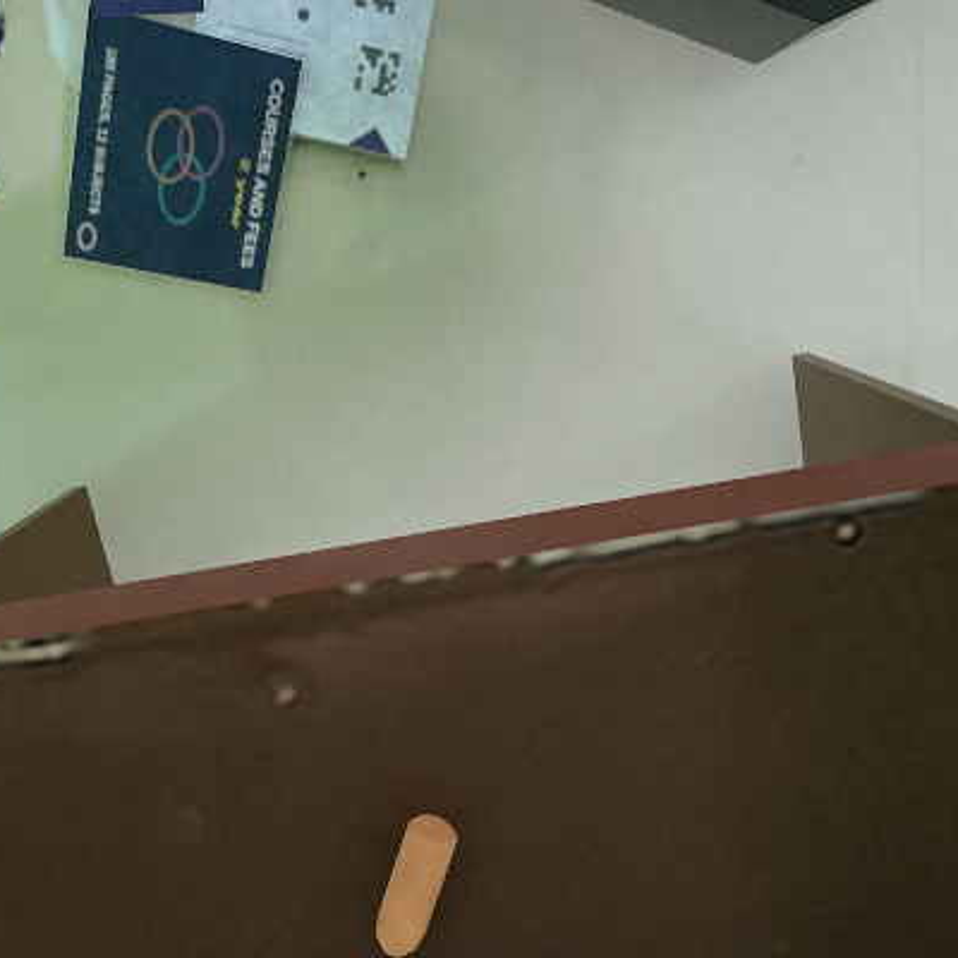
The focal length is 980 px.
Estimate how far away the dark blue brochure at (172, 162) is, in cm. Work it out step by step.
Physical size ≈ 26.8 cm
Edge pixels: (153, 272), (196, 34)
Apparent size = sqrt((196 - 153)^2 + (272 - 34)^2) = 242 px
Depth = focal length * physical size / apparent size = 980 * 26.8 / 242 = 108.5 cm
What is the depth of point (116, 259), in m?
1.154
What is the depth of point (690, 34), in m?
1.006
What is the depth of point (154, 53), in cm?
109.5
